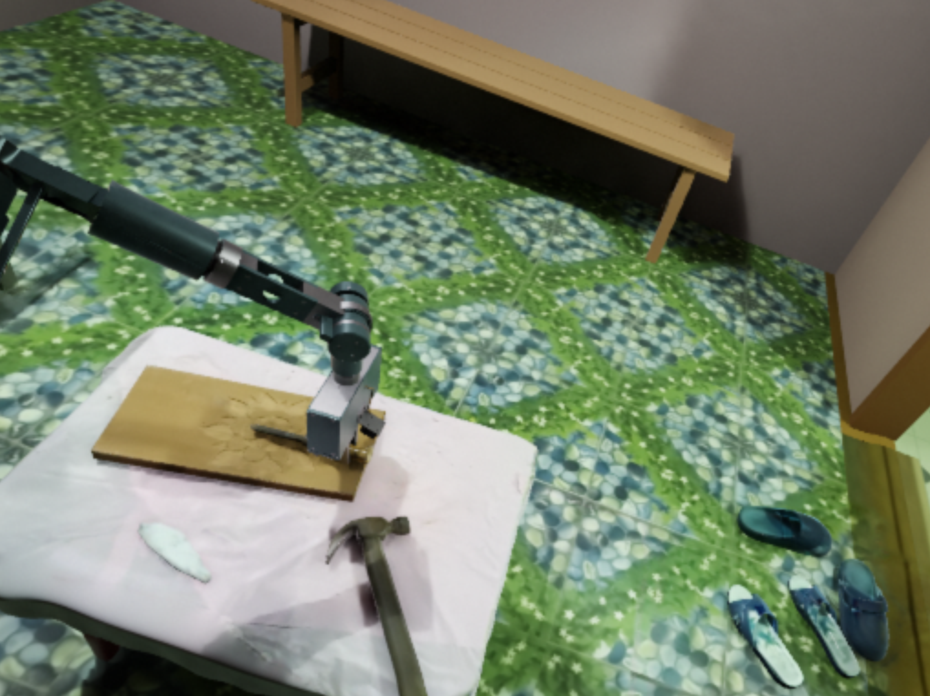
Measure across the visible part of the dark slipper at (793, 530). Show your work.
Actual span ≈ 25.7 cm
Edges: (738, 514), (831, 541)
Span in the image = √((831 - 738)² + (541 - 514)²) = 97 px
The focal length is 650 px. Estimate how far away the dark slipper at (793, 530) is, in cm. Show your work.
Distance = focal length × actual span / span in the image = 650 × 25.7 / 97 = 172.2 cm
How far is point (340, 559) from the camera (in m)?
0.90
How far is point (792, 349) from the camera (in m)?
2.39
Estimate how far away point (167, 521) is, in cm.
87.1
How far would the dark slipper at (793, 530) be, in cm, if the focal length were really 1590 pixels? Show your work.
Distance = focal length × actual span / span in the image = 1590 × 25.7 / 97 = 421.3 cm
